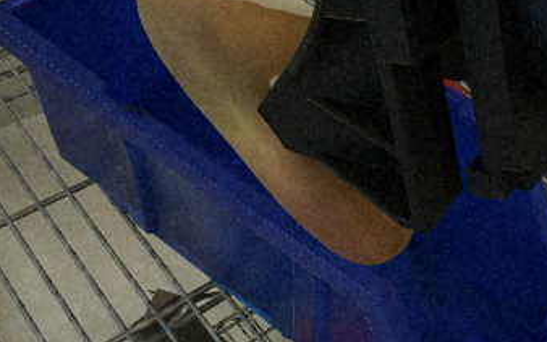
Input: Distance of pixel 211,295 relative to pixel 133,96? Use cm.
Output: 16
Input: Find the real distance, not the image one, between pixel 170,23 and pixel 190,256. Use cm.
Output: 27
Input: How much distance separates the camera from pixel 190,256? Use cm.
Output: 52
